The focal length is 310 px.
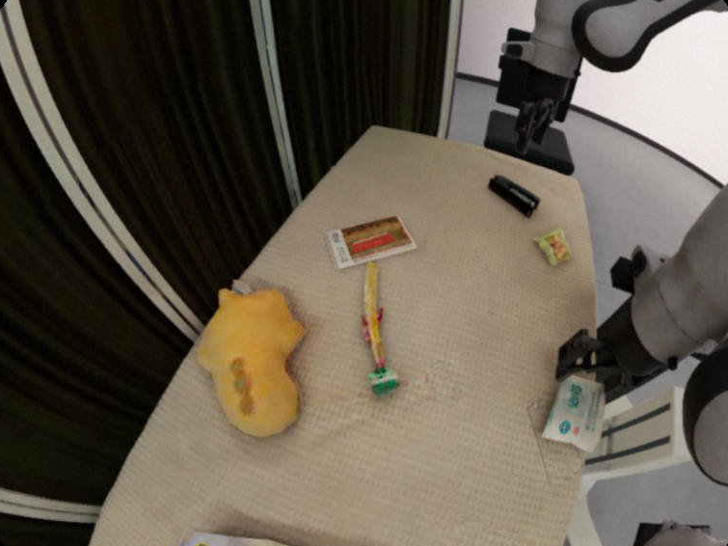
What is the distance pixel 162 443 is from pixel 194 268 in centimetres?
49.6

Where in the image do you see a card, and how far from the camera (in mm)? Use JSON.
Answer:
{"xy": [363, 246], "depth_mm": 533}

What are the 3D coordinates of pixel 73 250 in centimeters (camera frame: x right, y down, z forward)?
(-51.7, -4.1, 38.3)

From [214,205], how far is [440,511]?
792 millimetres

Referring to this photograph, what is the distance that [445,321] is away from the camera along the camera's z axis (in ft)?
1.451

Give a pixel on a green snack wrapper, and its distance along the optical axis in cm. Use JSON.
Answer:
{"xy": [562, 253], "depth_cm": 48.9}

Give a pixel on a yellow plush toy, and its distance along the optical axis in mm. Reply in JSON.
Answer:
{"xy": [258, 343], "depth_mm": 359}

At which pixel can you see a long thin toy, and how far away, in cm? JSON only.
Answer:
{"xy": [379, 383], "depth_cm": 35.5}

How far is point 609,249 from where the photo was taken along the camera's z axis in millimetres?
1413

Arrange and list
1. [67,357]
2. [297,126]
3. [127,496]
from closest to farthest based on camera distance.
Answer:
[127,496] < [67,357] < [297,126]

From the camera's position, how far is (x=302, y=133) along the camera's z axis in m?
0.891

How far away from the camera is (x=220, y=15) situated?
475 mm

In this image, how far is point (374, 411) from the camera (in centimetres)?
36.7

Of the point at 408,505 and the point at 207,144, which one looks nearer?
the point at 408,505

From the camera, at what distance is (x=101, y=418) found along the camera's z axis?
453 millimetres

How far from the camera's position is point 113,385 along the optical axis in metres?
0.495

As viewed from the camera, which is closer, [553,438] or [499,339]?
[553,438]

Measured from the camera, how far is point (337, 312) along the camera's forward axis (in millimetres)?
458

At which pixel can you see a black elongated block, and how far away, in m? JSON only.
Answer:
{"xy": [520, 194], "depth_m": 0.589}

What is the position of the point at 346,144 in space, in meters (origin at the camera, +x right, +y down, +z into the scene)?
(-0.058, -0.431, 0.982)

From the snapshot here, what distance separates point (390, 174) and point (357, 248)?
0.235 meters

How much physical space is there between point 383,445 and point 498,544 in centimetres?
20.1
